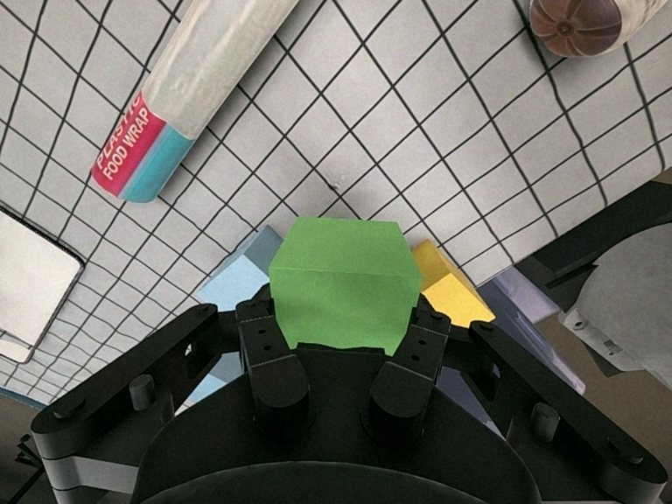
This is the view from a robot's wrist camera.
Q1. between the spot at pixel (299, 247) and the plastic food wrap roll seen at (193, 61) which is further from camera
A1. Checking the spot at pixel (299, 247) against the plastic food wrap roll seen at (193, 61), the farther from the camera turns out to be the plastic food wrap roll seen at (193, 61).

Q2. Estimate depth: the spot at pixel (42, 263).
A2. The camera is separated from the spot at pixel (42, 263) by 12 inches.

Q3. please estimate depth for the spot at pixel (172, 152)
A3. The spot at pixel (172, 152) sits 8 inches from the camera.

